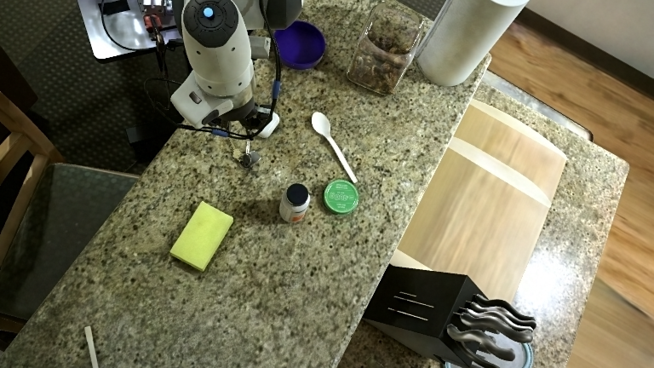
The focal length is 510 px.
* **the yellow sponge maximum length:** 11.3 cm.
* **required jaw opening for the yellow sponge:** 7.0 cm.
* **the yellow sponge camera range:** 93.2 cm.
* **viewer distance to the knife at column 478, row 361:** 84.4 cm.
